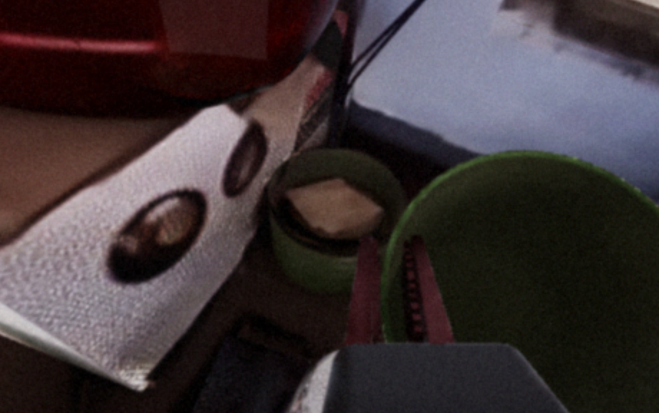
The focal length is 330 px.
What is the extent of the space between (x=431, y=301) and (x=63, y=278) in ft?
0.43

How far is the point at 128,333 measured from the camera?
184 millimetres

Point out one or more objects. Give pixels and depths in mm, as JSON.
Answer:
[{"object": "black cable", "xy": [417, 5], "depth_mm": 242}, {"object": "small black box", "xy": [268, 385], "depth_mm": 209}]

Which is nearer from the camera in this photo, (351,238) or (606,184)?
(606,184)

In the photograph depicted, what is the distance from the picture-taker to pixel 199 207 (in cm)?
19.7

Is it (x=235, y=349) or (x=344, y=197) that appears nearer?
(x=235, y=349)

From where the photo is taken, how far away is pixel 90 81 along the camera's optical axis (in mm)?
132

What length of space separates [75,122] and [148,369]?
0.16 m

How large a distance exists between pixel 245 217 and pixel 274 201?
1.34 inches

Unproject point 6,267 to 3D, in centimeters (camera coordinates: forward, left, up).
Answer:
(11.0, 9.3, -1.9)

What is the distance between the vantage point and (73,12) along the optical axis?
0.11m

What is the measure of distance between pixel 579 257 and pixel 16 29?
0.727 feet

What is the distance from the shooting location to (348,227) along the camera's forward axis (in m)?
0.28

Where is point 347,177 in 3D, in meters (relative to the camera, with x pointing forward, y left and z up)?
(0.329, -0.021, 0.027)

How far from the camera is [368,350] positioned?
0.124 feet

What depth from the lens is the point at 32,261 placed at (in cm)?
11.7

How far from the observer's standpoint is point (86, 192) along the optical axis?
12.7 centimetres

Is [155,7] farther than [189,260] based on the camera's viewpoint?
No
